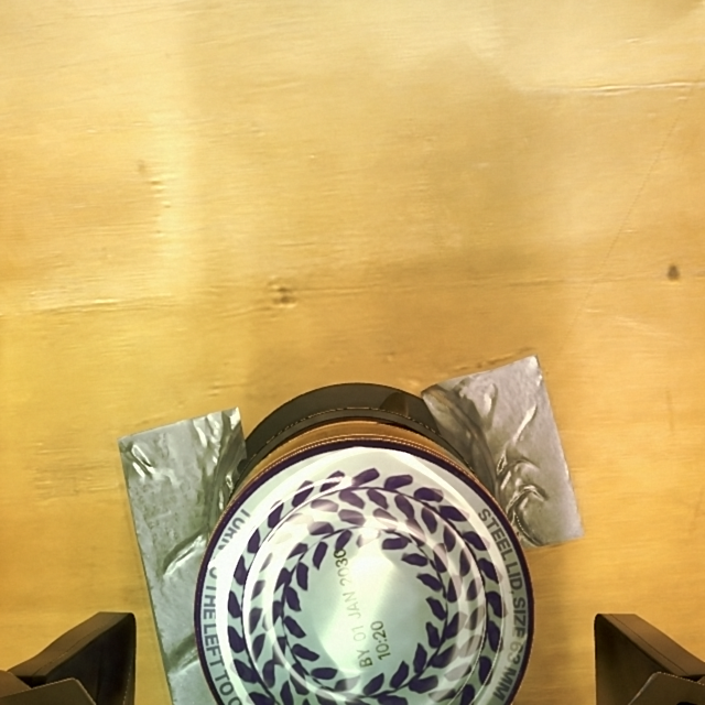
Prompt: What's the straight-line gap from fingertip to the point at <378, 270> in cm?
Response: 16.3 cm

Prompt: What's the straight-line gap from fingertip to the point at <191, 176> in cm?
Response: 20.1 cm

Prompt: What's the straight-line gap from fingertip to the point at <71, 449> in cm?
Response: 17.0 cm

